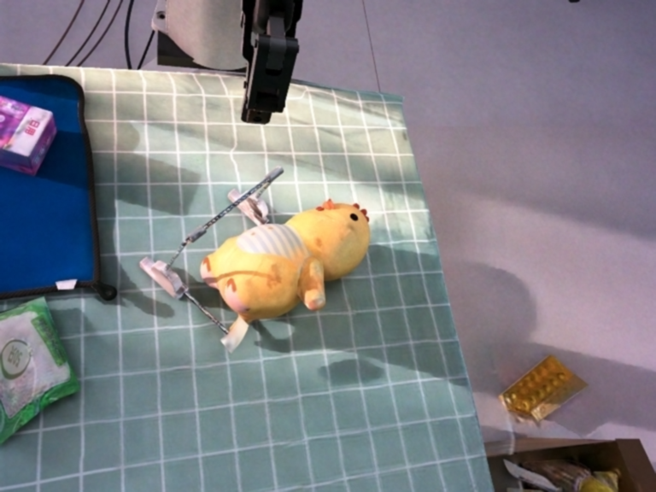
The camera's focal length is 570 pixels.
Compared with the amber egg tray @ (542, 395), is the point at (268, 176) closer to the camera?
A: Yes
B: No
A
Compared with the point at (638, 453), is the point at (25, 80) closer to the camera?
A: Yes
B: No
A
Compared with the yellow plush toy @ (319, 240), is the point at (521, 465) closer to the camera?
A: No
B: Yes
A
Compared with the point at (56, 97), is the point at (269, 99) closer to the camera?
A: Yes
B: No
A
